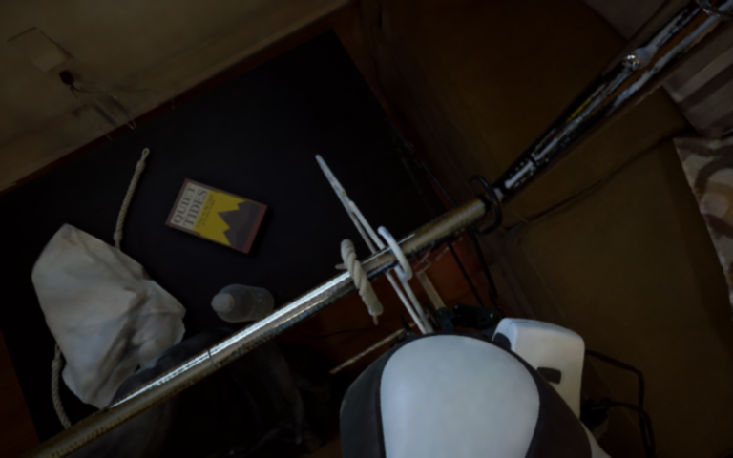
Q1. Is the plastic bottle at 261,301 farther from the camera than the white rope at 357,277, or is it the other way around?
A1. the plastic bottle

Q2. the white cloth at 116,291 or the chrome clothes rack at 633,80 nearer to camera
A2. the chrome clothes rack

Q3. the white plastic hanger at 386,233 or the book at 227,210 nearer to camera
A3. the white plastic hanger

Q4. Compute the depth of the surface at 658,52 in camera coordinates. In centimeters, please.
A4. 15.2 centimetres

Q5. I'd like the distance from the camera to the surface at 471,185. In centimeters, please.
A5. 87.6 centimetres

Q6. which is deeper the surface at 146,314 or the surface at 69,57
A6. the surface at 69,57

